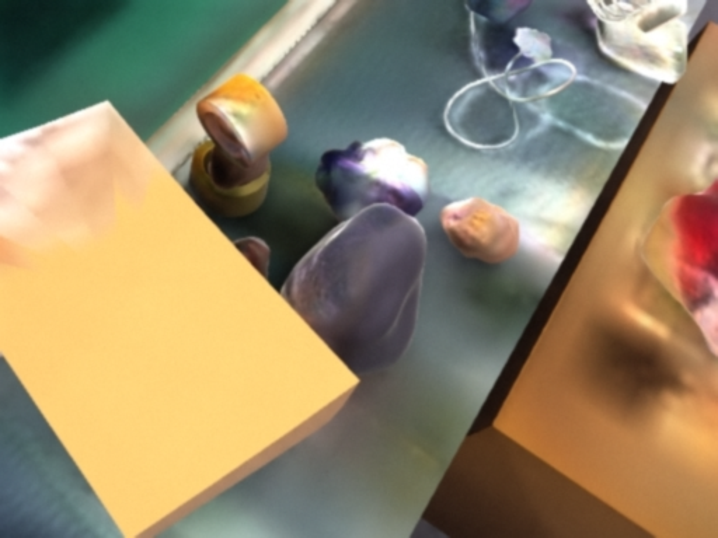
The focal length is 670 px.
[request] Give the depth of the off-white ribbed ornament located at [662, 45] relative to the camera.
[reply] Close to 35.3 inches.
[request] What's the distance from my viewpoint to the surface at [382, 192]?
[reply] The surface at [382, 192] sits about 27.0 inches away.
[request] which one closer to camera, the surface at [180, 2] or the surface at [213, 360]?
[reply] The surface at [213, 360], I think.
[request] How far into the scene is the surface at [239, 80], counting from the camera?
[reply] It's roughly 22.6 inches from the lens.
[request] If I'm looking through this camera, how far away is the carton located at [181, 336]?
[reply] The camera is 14.6 inches from the carton located at [181, 336].
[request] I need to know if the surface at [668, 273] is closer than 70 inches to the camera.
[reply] yep
